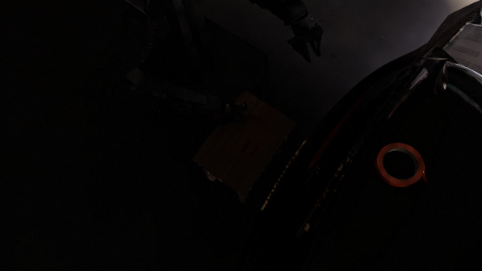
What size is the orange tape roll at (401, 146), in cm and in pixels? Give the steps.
True span ≈ 10.5 cm
Opposite edges: (376, 170), (422, 159)
Span in the image = √((422 − 376)² + (170 − 159)²) = 47 px
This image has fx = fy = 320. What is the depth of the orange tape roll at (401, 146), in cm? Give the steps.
Depth = focal length × true span ÷ span in the image = 320 × 10.5 ÷ 47 = 71.5 cm
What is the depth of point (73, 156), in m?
1.91
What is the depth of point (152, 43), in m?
2.14
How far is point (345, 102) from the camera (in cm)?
126.2
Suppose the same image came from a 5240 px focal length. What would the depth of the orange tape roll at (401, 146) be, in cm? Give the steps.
Depth = focal length × true span ÷ span in the image = 5240 × 10.5 ÷ 47 = 1170.6 cm
